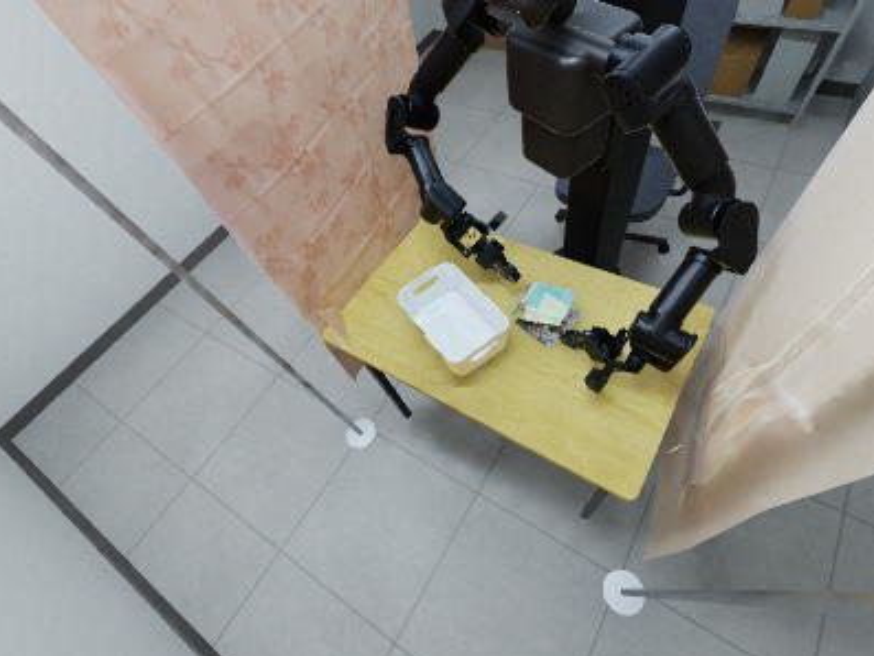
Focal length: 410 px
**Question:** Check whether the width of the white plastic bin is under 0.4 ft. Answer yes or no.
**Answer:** no

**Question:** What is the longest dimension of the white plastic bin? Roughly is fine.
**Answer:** 1 ft

